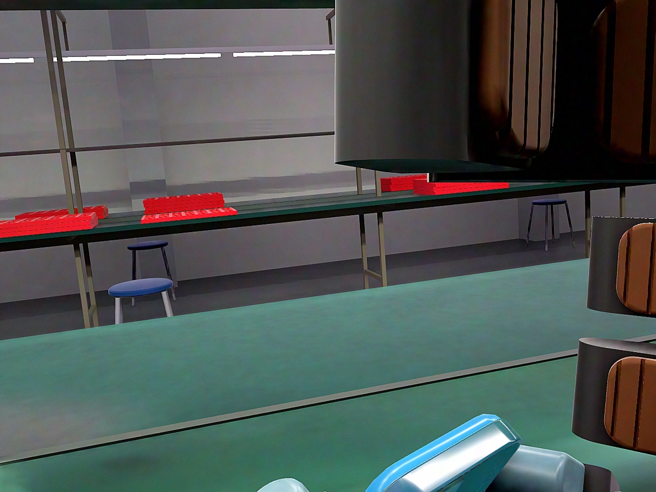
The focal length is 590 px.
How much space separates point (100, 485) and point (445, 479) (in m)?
0.52

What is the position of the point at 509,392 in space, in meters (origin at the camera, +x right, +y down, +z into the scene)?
(0.209, 0.168, 0.672)

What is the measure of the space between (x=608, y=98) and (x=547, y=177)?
0.01m

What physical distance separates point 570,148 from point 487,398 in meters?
0.64

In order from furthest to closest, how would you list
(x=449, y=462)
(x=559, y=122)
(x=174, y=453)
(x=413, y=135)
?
1. (x=174, y=453)
2. (x=449, y=462)
3. (x=559, y=122)
4. (x=413, y=135)

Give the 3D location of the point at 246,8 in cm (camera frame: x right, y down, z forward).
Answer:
(-9.1, -26.4, 65.0)

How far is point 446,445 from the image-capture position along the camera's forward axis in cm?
11.3

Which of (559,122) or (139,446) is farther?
(139,446)

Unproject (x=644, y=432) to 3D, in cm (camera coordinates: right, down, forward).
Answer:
(6.0, 3.5, 11.1)

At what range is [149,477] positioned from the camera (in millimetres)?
545

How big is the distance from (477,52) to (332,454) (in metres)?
0.56

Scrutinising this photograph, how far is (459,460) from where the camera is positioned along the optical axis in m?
0.11

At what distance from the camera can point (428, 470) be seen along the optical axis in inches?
4.25

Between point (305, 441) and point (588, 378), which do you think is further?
point (305, 441)

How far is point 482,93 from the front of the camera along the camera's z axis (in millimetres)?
45

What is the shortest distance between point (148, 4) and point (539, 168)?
62.7cm

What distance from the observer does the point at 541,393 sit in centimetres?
66.1

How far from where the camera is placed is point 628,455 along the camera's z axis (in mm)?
519

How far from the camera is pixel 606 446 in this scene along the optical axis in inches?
21.21

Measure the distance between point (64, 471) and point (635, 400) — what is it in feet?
1.92

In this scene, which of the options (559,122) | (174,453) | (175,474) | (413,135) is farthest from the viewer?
(174,453)

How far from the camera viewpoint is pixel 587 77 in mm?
62

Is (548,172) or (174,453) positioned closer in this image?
(548,172)
